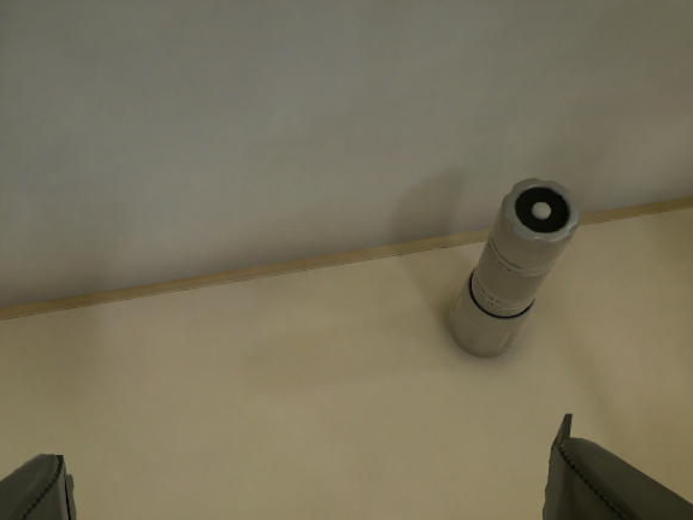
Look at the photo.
Query: The grey flashlight located at (485, 300) and the grey cylinder located at (522, 211): which one is nearer to the camera?
Result: The grey cylinder.
Query: Work out which of point (235, 318) and point (426, 120) is closer to the camera.
Result: Point (426, 120).
Query: Camera distance of point (614, 431) in cm? A rough figure will do.
Result: 36 cm.
